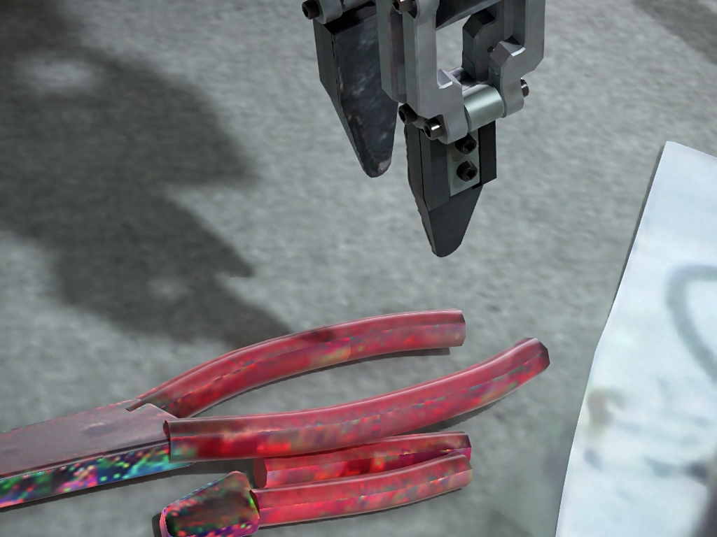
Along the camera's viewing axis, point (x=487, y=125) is 46.0 centimeters out.
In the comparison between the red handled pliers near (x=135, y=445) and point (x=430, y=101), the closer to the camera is point (x=430, y=101).
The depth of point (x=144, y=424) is 51.3 centimeters.
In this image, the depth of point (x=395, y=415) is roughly 53.0 centimeters.
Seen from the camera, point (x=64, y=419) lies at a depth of 51.1 centimeters.
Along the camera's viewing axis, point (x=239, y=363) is 54.8 centimeters out.
